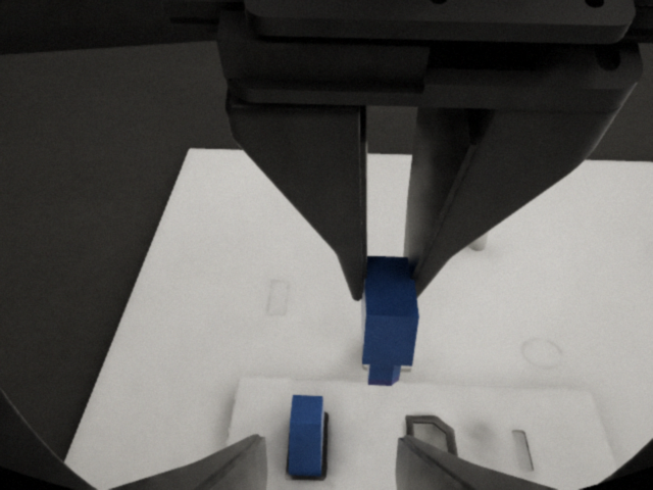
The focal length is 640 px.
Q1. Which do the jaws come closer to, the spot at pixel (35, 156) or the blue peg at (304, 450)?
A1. the blue peg at (304, 450)

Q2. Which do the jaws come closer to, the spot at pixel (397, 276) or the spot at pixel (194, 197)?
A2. the spot at pixel (397, 276)

